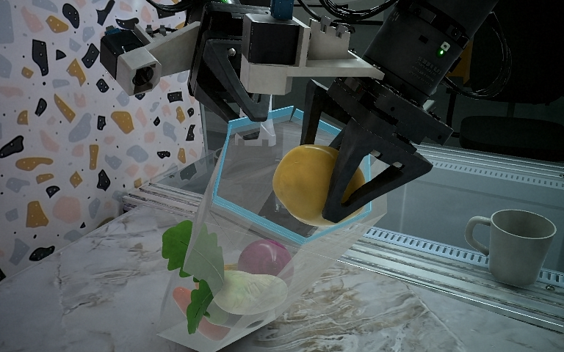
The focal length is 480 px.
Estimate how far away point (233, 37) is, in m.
0.414
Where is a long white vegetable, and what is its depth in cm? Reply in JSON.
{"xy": [175, 253], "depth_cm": 44.5}
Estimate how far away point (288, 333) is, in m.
0.621
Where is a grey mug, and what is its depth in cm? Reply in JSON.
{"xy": [511, 237], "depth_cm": 66.6}
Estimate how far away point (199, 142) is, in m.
1.191
